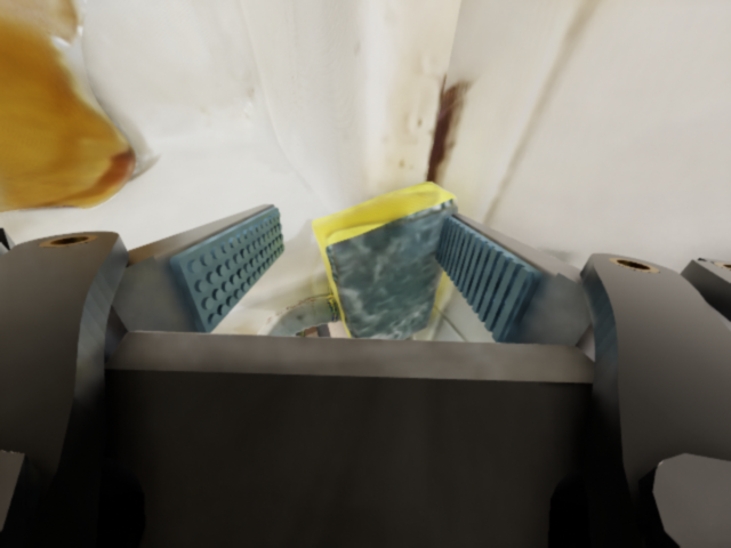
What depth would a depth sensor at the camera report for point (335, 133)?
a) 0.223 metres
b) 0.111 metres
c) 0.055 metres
b)
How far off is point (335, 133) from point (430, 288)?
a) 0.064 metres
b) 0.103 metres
b)
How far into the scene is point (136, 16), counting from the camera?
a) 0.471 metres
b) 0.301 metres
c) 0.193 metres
c)
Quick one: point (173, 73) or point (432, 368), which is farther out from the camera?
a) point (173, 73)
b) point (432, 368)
a)
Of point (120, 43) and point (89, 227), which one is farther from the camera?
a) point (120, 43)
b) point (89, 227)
a)
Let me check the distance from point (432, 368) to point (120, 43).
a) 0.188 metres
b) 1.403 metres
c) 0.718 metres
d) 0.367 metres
d)
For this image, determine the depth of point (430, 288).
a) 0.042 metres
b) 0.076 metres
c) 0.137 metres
c)
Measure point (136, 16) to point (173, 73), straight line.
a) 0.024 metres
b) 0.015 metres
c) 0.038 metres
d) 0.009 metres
c)
